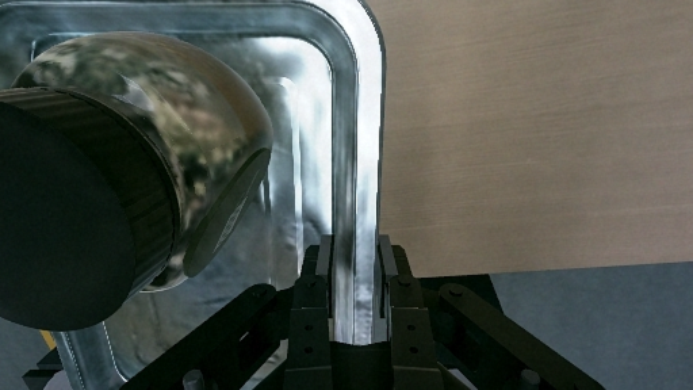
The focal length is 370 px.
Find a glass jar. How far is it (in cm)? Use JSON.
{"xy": [138, 84], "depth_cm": 10.3}
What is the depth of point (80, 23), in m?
0.16
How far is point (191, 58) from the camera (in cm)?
11.9
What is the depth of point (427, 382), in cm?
9.2
